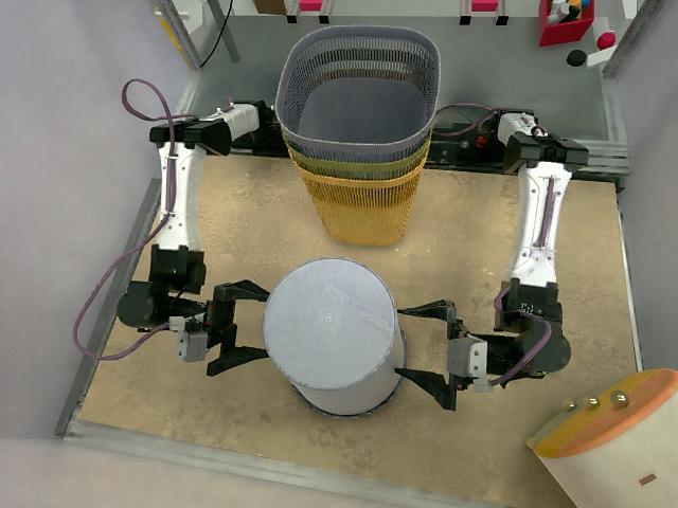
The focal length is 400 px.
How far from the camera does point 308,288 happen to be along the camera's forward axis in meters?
0.592

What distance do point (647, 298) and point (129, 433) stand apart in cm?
110.5

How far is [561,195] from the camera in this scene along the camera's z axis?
0.568 metres

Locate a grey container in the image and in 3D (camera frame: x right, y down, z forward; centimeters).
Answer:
[379,120], at (8.6, -28.2, 83.7)

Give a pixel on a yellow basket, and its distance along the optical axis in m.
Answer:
(349, 219), 0.802 m

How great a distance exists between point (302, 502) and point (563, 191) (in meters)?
0.602

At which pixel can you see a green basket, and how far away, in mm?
(417, 158), 621 mm

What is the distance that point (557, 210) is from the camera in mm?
568

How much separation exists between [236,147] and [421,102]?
0.556m

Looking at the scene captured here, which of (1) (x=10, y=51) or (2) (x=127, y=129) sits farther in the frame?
(2) (x=127, y=129)

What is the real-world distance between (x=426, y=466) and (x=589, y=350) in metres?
0.392

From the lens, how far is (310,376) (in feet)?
1.769

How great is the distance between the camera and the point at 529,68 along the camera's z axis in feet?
3.572

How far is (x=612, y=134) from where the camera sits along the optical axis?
0.975 metres

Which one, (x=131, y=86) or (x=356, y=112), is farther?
(x=131, y=86)

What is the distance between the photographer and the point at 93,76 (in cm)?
89.9

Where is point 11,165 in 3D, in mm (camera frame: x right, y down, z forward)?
(-607, -164, 738)

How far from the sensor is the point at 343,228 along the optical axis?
0.852m

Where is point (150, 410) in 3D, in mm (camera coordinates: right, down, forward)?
(-392, 325, 830)

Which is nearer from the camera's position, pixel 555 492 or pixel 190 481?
pixel 190 481
